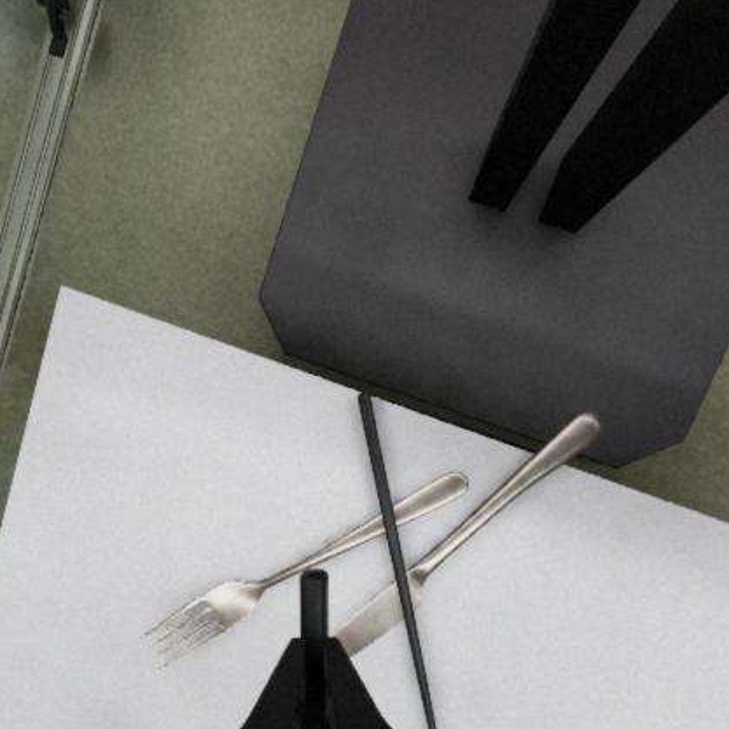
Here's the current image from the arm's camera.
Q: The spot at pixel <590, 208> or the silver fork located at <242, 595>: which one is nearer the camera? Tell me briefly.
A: It's the silver fork located at <242, 595>.
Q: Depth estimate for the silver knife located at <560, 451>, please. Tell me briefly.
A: Looks like 221 millimeters.
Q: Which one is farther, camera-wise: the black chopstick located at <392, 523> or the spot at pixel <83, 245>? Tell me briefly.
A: It would be the spot at pixel <83, 245>.
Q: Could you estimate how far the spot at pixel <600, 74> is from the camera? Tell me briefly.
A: That's 676 millimeters.
